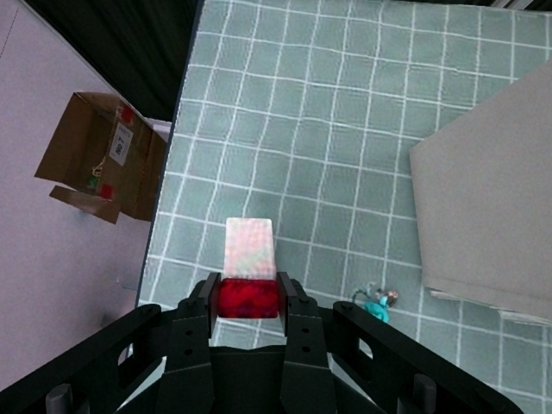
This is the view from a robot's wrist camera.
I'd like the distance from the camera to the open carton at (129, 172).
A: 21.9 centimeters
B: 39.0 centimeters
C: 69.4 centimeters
C

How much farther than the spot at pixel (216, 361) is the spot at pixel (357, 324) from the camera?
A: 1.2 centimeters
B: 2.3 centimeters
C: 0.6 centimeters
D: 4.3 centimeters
B

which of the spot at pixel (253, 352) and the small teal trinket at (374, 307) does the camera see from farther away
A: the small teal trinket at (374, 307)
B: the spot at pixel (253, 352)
A

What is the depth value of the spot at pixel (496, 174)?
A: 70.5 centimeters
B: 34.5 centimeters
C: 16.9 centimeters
C

